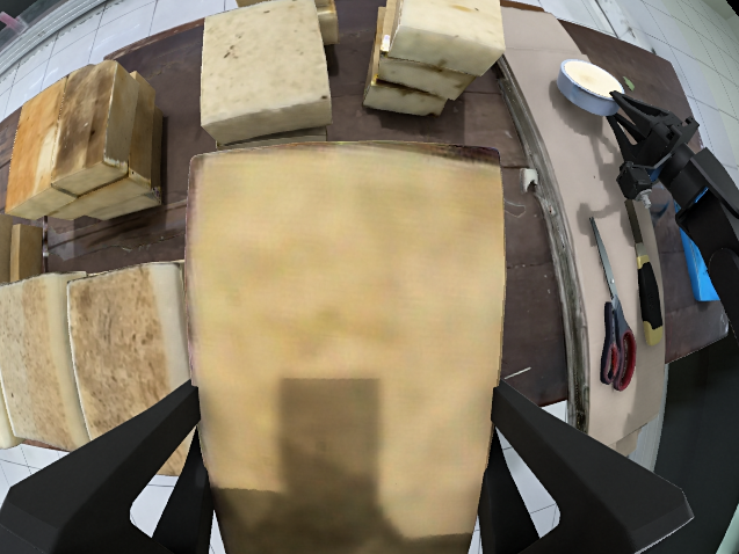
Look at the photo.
Horizontally, the dark stained block at (101, 145) is offset from the gripper to the left.
Lining my fingers up with the speckled block at (254, 58) takes a sideways move of 7.1 cm left.
The fingertips would draw even with the speckled block at (254, 58) after a forward move of 19.8 cm.
Measured at the fingertips, my distance to the pale block at (434, 6) is 30.4 cm.
Depth-wise, along the approach, the rectangular block at (116, 187) lies in front of the fingers by 21.0 cm.
